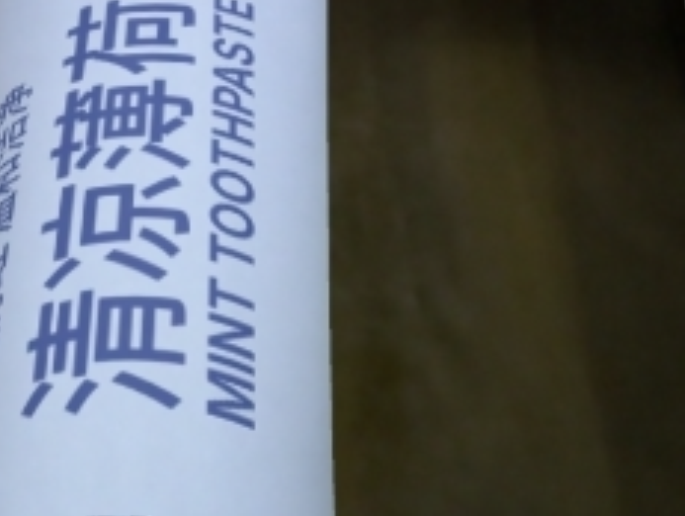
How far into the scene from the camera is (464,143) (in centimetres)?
44.3

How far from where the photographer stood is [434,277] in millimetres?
412

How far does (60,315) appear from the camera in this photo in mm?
115

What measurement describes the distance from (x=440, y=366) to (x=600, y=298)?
0.148 feet

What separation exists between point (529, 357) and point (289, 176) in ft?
0.89

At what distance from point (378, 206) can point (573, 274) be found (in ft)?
0.17

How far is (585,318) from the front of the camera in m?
0.41

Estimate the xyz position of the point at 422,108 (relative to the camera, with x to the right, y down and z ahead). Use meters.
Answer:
(0.021, -0.039, 0.451)

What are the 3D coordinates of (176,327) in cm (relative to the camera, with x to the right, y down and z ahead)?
(-1.1, 0.5, 11.4)

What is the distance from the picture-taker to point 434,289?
41.0 cm

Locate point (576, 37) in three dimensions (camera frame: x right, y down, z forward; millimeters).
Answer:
(65, -61, 474)

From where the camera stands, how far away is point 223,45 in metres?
0.14

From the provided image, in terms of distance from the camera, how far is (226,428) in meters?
0.11

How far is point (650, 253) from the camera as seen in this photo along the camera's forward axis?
421 mm

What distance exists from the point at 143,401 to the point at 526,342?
29.7 cm

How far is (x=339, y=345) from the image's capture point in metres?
0.40
